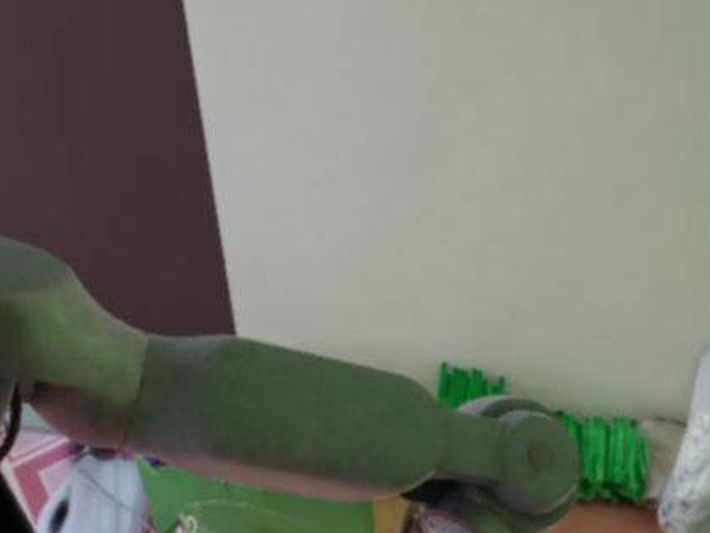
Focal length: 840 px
Relative to the camera, point (681, 532) sits at a depth of 847 millimetres.
From the viewpoint of this photo, point (526, 511) is 522 millimetres away.
The depth of point (346, 465) is 472 millimetres.
Straight-line distance, point (303, 429) to point (526, 511): 155 millimetres.
A straight line from point (346, 465) to point (319, 428) would be 26 millimetres long.
